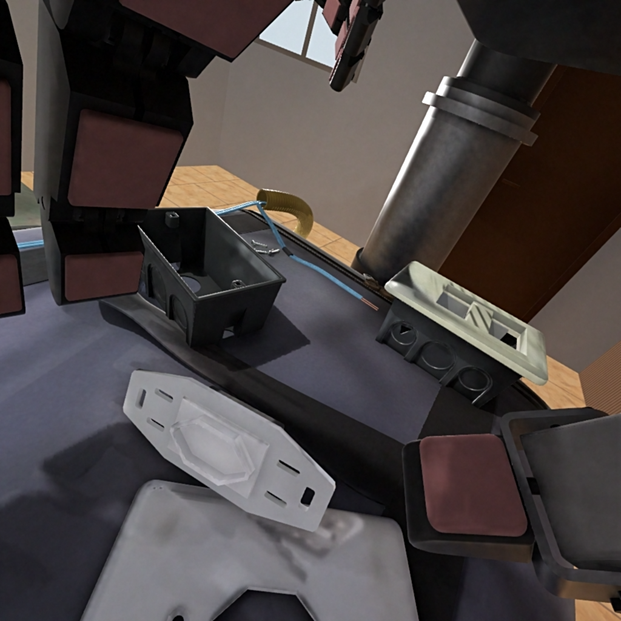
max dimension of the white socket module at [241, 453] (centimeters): 10
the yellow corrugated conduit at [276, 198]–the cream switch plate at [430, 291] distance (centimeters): 23
